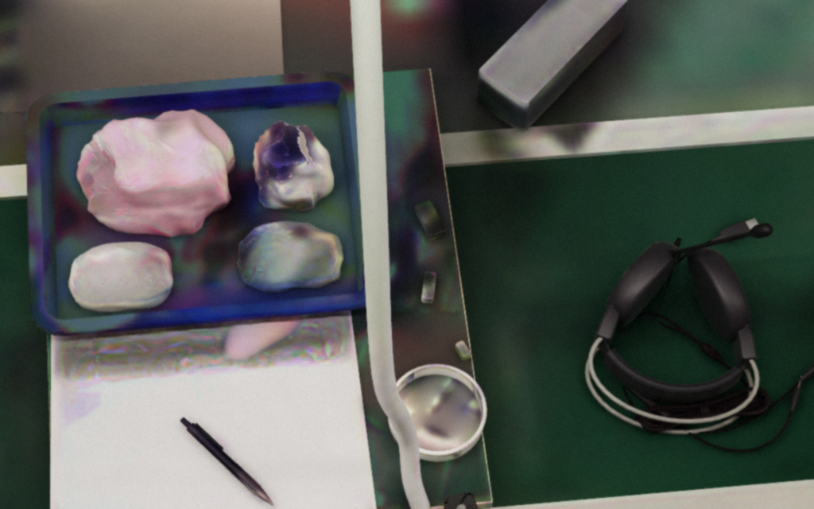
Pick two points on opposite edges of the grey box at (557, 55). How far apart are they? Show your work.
True size ≈ 8.6 cm
Edge pixels: (524, 23), (578, 76)
Size in pixels = sqrt((578 - 524)^2 + (76 - 23)^2) = 76 px
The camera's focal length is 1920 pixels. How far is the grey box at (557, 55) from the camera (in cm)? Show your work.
Distance = focal length * true size / size in pixels = 1920 * 8.6 / 76 = 217.3 cm
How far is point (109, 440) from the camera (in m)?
1.804
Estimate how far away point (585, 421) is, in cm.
189.8
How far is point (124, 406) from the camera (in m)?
1.821
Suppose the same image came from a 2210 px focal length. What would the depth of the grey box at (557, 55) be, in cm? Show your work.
Distance = focal length * true size / size in pixels = 2210 * 8.6 / 76 = 250.1 cm
